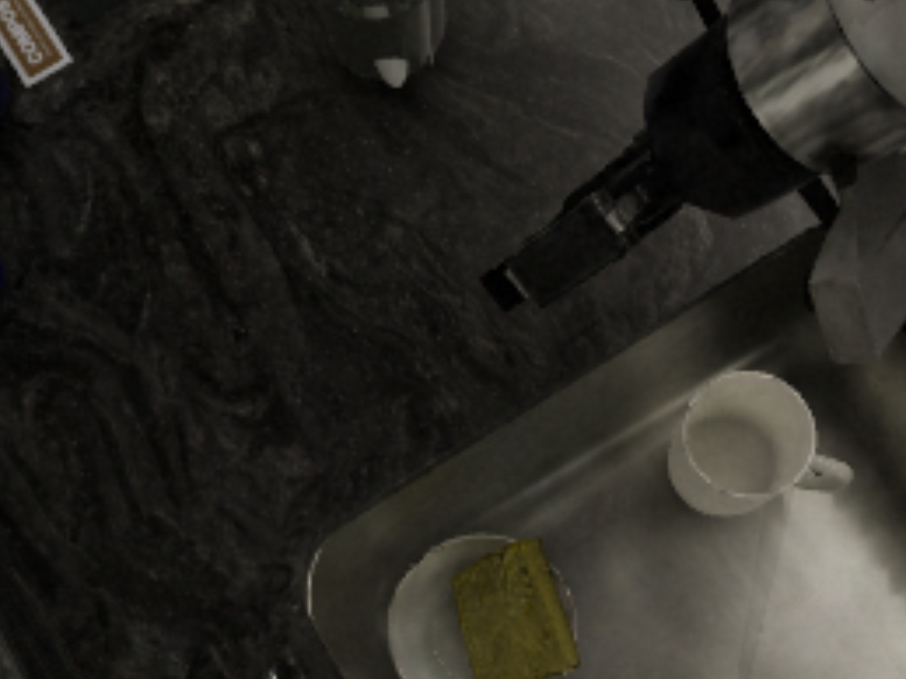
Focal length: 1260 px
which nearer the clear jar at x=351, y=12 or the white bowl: The clear jar
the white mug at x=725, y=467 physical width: 4 inches
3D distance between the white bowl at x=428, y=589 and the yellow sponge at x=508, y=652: 3 inches
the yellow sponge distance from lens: 30 inches
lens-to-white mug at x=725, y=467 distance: 33 inches
